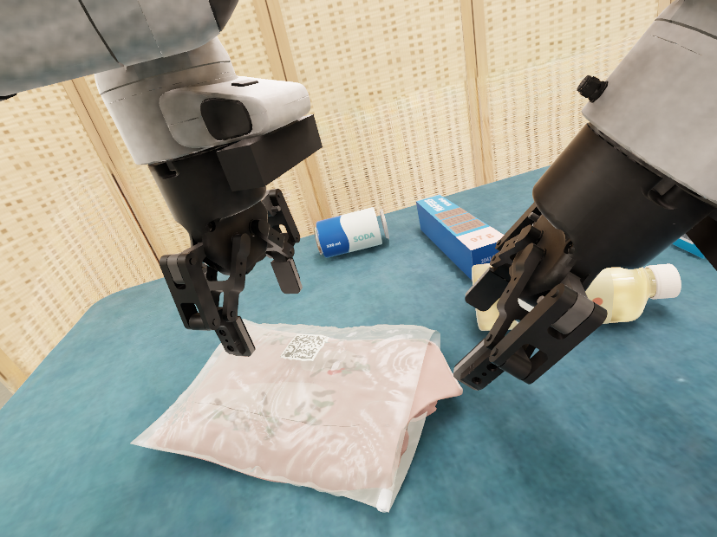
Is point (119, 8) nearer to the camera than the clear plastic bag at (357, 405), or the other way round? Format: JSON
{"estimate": "point (119, 8)"}
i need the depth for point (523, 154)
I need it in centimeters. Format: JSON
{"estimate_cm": 115.2}
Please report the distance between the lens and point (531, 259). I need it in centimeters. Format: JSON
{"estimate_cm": 23.0}
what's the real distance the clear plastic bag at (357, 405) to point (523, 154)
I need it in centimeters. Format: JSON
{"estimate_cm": 107.4}
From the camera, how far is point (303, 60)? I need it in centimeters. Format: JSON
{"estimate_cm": 95.8}
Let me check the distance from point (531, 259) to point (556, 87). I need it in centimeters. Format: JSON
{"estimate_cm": 108.4}
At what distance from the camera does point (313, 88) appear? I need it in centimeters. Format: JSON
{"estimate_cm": 99.0}
